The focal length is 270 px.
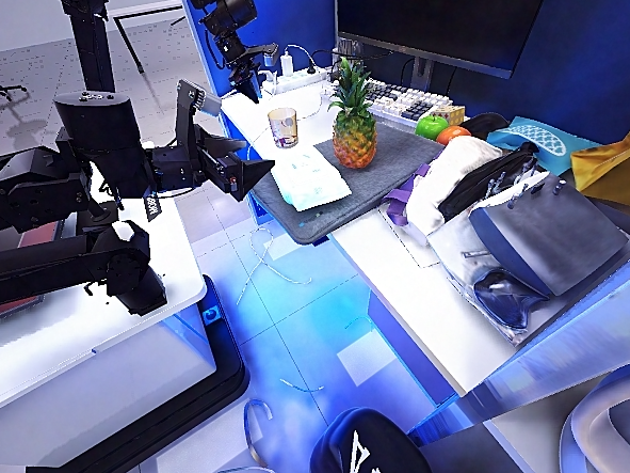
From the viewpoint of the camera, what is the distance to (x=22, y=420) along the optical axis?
60.6 centimetres

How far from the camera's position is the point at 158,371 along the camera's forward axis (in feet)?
2.487

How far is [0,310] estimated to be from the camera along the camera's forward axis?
1.340ft

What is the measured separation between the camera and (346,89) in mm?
526

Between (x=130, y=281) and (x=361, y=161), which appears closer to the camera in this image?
(x=130, y=281)

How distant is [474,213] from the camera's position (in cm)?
42.5

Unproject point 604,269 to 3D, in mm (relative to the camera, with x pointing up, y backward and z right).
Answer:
(-49, -411, 443)

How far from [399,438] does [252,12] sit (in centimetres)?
95.9

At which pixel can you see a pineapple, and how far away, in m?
[351, 131], 0.562 m

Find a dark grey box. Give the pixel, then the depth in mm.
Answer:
(552,255), 390 mm

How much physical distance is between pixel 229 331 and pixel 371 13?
1.175m

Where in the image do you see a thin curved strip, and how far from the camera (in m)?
(257, 403), 0.990 m

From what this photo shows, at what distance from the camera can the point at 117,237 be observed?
1.148ft

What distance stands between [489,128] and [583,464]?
0.629m

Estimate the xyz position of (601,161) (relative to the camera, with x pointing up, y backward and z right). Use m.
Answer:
(0.135, -0.479, 0.516)

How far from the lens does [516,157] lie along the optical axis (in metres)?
0.528

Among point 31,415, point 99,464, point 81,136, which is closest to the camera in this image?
point 81,136

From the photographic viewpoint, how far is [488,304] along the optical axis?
385mm

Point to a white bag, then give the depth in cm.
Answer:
(422, 188), 53.1 cm

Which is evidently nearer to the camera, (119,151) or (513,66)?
(119,151)

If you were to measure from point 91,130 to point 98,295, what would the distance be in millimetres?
348
